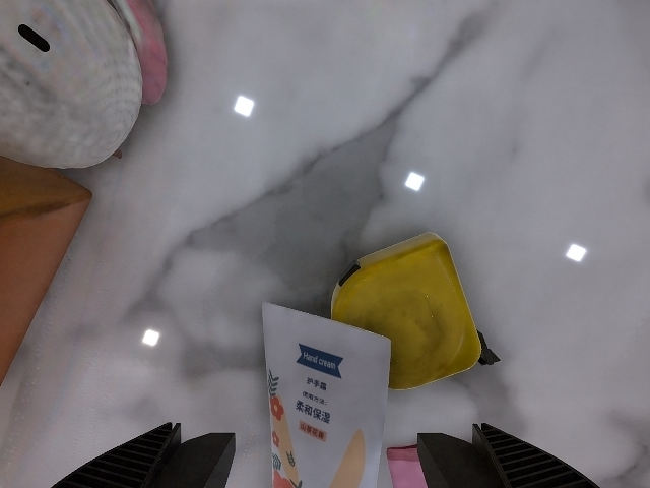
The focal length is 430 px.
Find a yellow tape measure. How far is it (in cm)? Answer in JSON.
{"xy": [376, 290], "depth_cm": 15.1}
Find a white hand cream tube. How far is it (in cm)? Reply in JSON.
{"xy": [309, 433], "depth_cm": 15.7}
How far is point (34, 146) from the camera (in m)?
0.124
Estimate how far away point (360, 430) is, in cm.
14.8
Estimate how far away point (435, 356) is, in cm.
15.7
